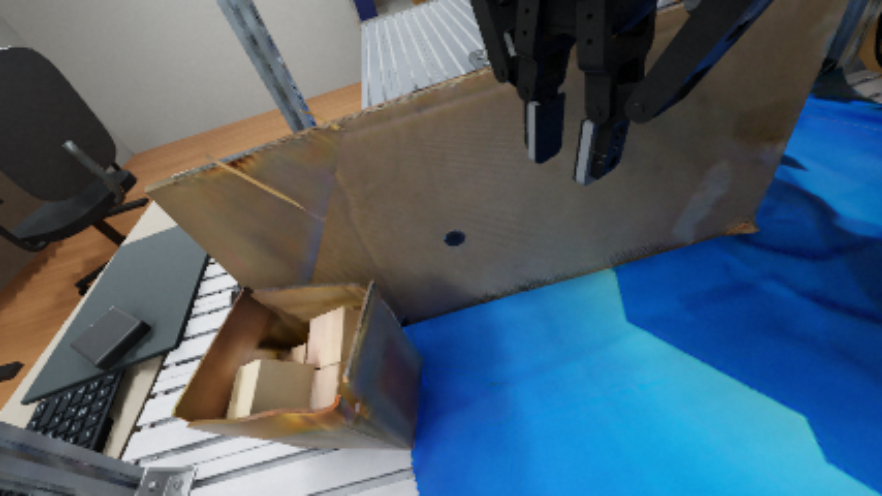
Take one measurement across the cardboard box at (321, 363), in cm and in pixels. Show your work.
Actual size ~ 21.0 cm
Edges: (200, 361), (423, 366)
Size in pixels = sqrt((423 - 200)**2 + (366 - 361)**2) = 223 px
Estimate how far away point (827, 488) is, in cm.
26.0
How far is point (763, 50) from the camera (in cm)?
29.0
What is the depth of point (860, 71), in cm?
59.2
